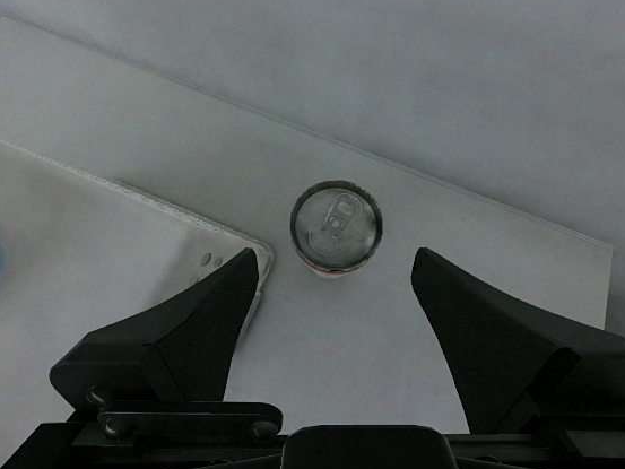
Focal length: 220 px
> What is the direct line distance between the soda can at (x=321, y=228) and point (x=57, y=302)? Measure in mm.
Approx. 151 mm.
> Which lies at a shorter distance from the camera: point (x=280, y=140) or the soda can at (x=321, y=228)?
The soda can at (x=321, y=228).
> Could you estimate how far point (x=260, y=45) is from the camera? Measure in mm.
Approx. 211 mm.
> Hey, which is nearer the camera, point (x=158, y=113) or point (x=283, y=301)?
Point (x=283, y=301).
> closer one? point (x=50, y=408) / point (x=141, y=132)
Point (x=50, y=408).
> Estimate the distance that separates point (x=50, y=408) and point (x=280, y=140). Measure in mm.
Approx. 300 mm.
